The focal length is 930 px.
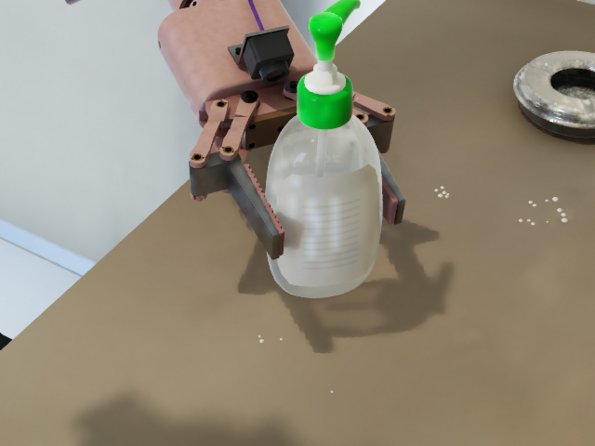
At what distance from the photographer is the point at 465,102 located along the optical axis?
0.754 m

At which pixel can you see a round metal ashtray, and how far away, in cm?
(538, 72), 73.5 cm

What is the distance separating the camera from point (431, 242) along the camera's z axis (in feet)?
2.068

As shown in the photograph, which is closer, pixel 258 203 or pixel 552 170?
pixel 258 203

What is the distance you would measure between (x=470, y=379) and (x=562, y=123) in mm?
250

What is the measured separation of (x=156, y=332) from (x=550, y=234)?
10.75 inches

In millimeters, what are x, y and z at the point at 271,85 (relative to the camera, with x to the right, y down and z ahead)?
(-16, -85, 575)

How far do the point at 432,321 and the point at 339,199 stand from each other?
123 mm

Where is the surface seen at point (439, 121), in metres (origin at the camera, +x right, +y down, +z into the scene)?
(0.112, -0.081, 0.736)

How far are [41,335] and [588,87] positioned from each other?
0.474 metres

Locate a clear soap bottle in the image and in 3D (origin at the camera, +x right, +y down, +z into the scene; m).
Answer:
[325, 220], at (0.015, -0.001, 0.507)

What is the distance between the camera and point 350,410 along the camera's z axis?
528 millimetres

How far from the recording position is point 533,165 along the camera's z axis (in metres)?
0.691

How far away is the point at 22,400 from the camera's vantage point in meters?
0.539

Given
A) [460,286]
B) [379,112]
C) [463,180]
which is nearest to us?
[379,112]

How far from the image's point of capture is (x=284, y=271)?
1.759 feet

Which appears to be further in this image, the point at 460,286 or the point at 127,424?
the point at 460,286

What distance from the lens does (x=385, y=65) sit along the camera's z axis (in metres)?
0.799

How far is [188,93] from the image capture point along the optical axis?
0.580m
